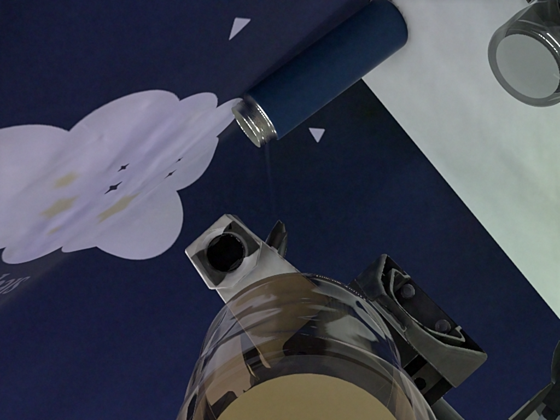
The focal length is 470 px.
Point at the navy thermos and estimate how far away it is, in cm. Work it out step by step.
Position in the image: (315, 68)
Endpoints: (242, 130), (400, 12)
Size in the image = √((400 − 242)² + (130 − 12)²) = 197 px
Physical size ≈ 21.9 cm
Depth = focal length × physical size ÷ size in the image = 470 × 21.9 ÷ 197 = 52.2 cm
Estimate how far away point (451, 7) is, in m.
0.448
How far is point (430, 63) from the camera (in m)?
0.535
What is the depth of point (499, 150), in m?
0.532
